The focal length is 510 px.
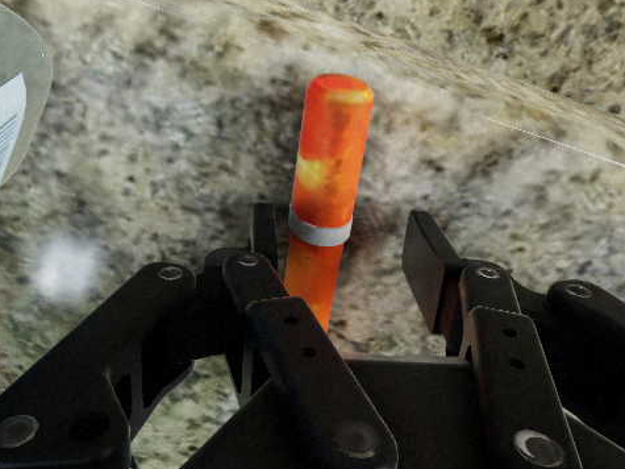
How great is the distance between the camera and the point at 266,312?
98 mm

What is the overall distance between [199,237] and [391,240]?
0.068 metres

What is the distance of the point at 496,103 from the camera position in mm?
161

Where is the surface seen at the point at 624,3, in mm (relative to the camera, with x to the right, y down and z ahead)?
(146, -109, 246)

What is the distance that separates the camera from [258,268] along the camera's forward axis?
0.120 metres

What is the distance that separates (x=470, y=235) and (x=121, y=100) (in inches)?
4.87

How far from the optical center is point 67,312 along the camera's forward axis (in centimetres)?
20.5

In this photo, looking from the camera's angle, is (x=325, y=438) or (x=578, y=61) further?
(x=578, y=61)

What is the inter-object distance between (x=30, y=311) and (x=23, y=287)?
13mm

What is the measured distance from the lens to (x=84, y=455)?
7.3cm

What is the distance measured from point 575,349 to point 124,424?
9.9 centimetres

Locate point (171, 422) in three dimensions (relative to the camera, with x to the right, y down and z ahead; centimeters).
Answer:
(-6.7, 8.7, 24.6)

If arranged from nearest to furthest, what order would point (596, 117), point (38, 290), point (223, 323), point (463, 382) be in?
point (463, 382)
point (223, 323)
point (38, 290)
point (596, 117)

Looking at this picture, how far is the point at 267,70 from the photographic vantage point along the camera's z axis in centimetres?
14.6

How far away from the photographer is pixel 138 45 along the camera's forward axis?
0.462 feet

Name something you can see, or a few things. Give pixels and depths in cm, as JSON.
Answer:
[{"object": "orange marker", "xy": [312, 244], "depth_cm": 16.0}]

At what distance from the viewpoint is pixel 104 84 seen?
0.148m

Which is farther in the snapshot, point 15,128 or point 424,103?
point 424,103
